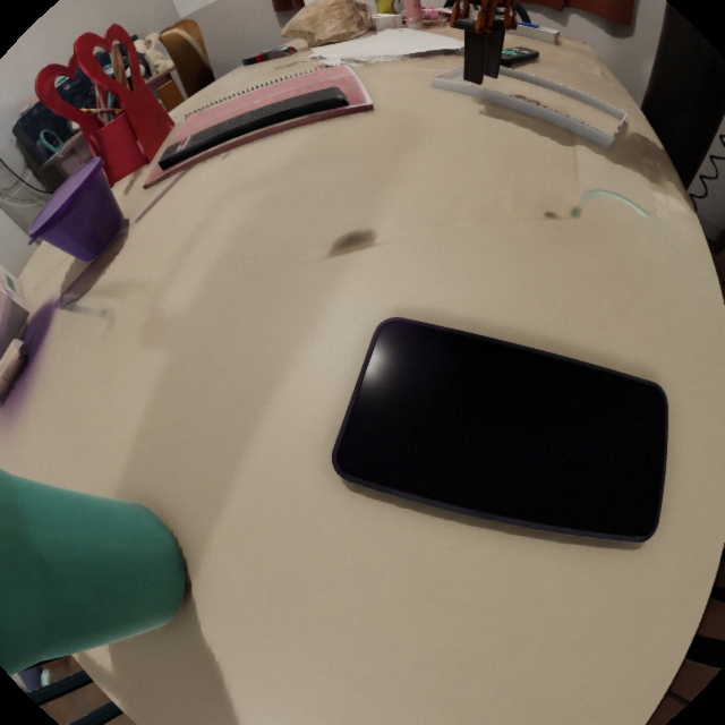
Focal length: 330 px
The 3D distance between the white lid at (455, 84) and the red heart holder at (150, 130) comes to 43.7 cm.
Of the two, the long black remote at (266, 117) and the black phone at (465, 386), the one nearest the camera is the black phone.
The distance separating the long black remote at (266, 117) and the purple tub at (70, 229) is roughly 23.3 cm.
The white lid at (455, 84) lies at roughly 27.4 cm from the camera.
